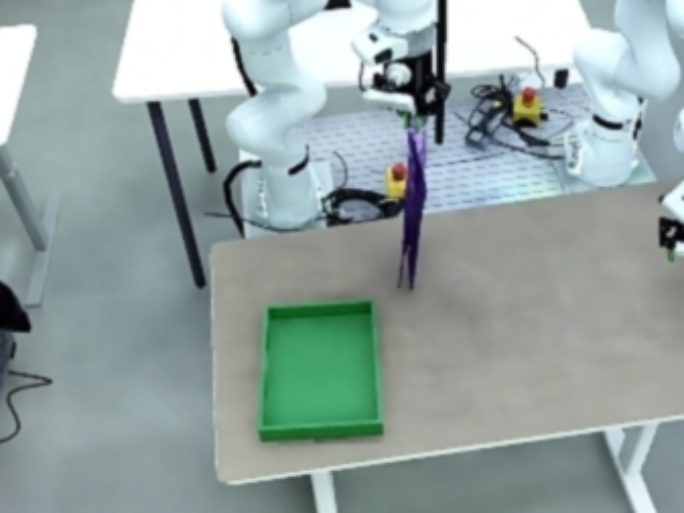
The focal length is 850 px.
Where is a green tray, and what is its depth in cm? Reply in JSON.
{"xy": [311, 376], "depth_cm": 168.4}
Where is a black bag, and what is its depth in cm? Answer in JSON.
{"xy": [9, 313], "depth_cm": 237.3}
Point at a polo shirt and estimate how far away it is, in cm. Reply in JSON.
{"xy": [415, 157], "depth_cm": 152.3}
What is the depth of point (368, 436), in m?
1.588
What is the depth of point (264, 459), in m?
1.569
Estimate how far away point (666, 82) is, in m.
1.892
